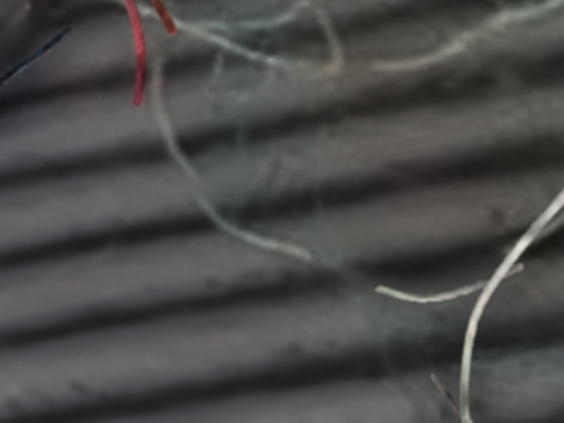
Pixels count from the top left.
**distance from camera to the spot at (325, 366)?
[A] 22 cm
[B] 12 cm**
A

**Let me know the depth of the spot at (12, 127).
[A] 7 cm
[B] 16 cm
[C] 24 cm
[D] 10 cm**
C

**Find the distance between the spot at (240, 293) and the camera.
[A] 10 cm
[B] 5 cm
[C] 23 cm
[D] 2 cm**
C

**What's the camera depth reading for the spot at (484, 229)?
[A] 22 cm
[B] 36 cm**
A

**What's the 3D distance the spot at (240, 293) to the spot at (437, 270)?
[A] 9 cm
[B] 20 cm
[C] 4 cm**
C

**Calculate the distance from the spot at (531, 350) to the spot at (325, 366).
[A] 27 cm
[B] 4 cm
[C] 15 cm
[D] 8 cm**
B

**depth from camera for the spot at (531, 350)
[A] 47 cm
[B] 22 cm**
B

